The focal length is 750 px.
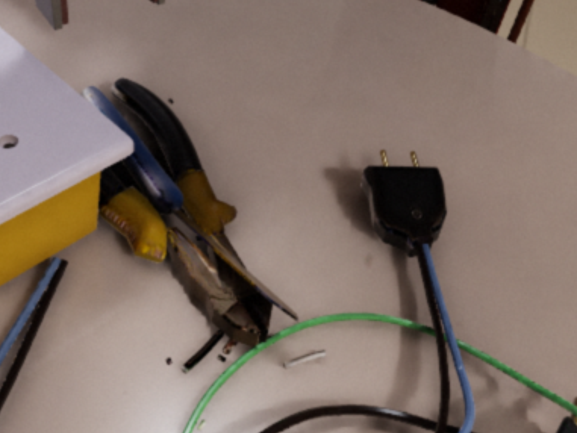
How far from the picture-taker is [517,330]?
342 millimetres

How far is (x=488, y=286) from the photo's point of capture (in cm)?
35.7

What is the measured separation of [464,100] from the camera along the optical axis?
1.480 ft

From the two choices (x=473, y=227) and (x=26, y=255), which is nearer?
(x=26, y=255)

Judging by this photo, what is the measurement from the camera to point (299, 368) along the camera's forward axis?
1.031 feet

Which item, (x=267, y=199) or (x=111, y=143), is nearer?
(x=111, y=143)

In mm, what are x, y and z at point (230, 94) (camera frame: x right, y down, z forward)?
(-32, -69, 423)

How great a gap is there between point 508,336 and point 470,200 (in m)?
0.083

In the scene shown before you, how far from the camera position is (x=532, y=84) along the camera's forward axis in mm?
473

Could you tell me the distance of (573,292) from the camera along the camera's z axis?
36.2cm

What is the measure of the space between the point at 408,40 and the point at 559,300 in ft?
0.683

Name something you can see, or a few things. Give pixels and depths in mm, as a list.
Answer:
- black plug (411, 200): 355 mm

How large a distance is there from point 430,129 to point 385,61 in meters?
0.064

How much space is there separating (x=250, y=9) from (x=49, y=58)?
0.133 m

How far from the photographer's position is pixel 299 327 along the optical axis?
323 mm

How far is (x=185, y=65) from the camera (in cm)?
43.4

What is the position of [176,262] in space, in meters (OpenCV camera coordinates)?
(-0.049, 0.020, 0.335)

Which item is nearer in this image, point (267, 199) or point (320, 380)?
point (320, 380)
